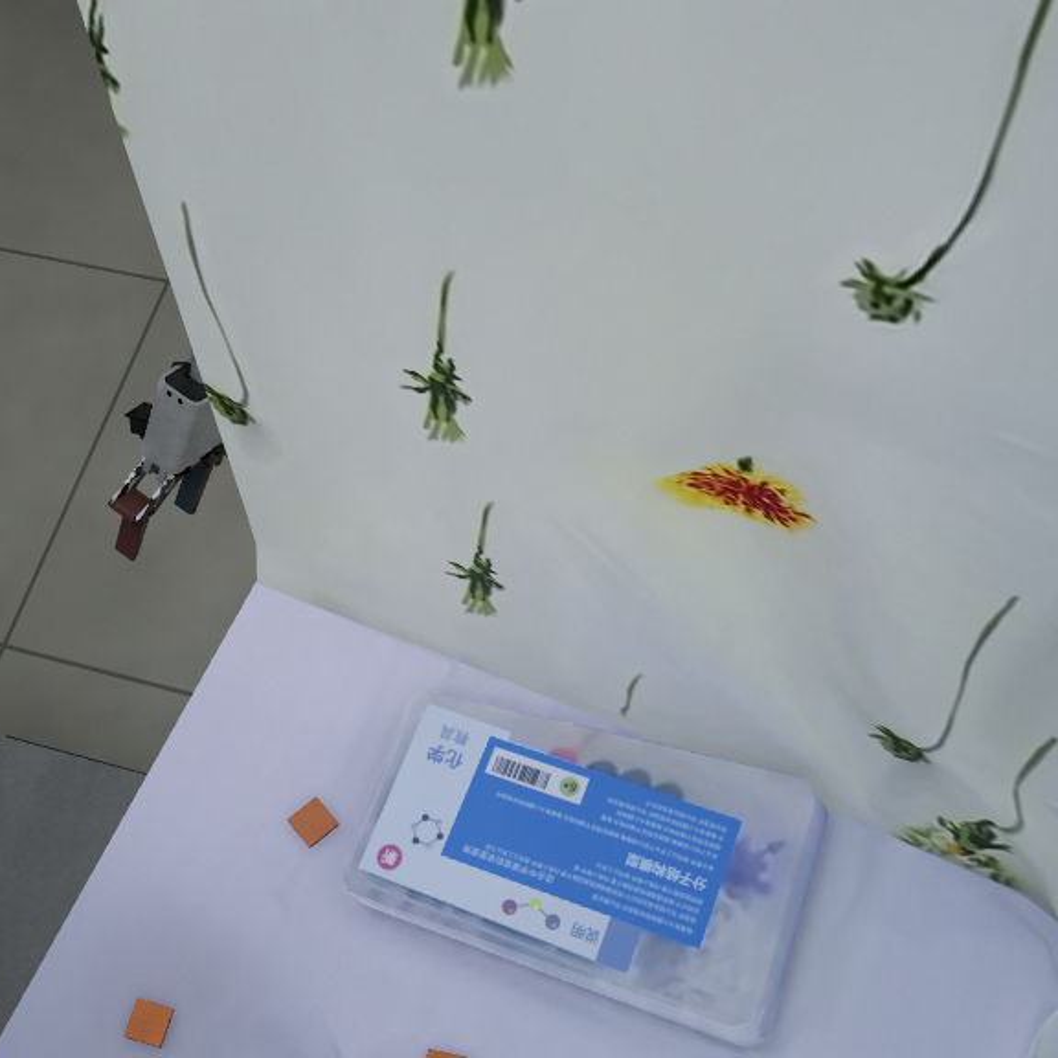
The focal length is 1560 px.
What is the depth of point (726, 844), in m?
0.99
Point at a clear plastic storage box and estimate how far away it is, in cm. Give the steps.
Position in the image: (662, 915)
Edges: (382, 766), (798, 922)
Apparent size = √((798 − 382)² + (922 − 766)²) = 444 px
Physical size ≈ 28.1 cm
Distance from the camera = focal length × physical size / apparent size = 1560 × 28.1 / 444 = 98.7 cm
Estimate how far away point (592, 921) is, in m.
0.97
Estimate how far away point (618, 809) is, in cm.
100.8
